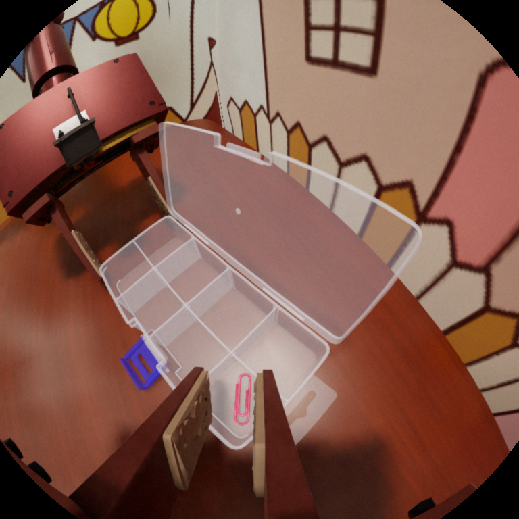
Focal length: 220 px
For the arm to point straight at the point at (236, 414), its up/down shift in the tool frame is 0.9 in down.
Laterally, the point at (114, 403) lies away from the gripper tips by 3.0 in to the left.
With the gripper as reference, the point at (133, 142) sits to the left.
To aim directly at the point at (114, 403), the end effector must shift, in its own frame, down.
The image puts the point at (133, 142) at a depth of 4.7 in.
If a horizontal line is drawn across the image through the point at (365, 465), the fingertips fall above it.
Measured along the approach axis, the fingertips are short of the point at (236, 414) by 0.8 in.
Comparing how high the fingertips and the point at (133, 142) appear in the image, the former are lower.
